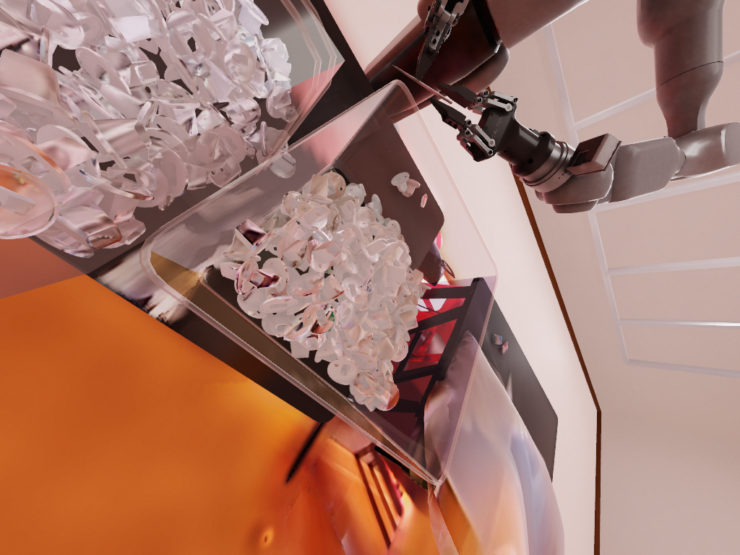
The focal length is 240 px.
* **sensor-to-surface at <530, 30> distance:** 0.563 m
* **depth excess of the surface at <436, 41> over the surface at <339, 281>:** 0.059 m
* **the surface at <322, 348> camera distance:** 0.259 m
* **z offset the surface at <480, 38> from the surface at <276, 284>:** 0.384 m
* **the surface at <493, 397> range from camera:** 0.502 m
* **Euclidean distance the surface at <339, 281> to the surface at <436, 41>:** 0.342 m
